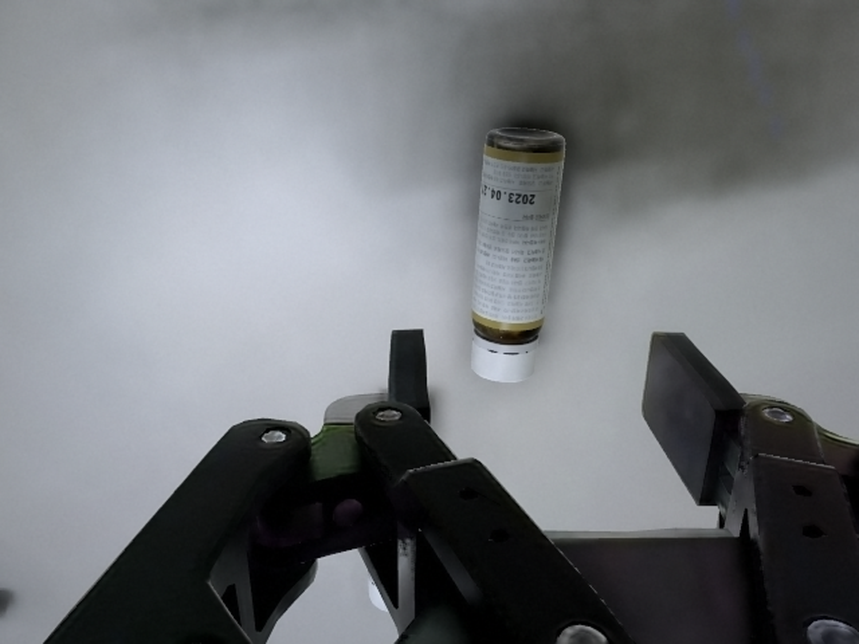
- For the next grasp on pixel column 77, row 326, shift left or shift right? Format: JSON
- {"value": "left"}
- Lateral offset direction of pixel column 34, row 381 relative to the TCP: left or right? Format: JSON
- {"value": "left"}
- How much lateral travel brings the tool tip in line with pixel column 603, row 150, in mm? Format: JSON Count right as positive.
- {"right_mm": 35}
- Tool tip moves 140 millimetres along its heading. Still short of the white bottle at column 520, row 240 afterwards? Format: JSON
- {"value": false}
- How far ahead of the fingertips is pixel column 34, row 381, measured along the gripper's pointing direction, in mm? Format: JSON
- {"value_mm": 83}
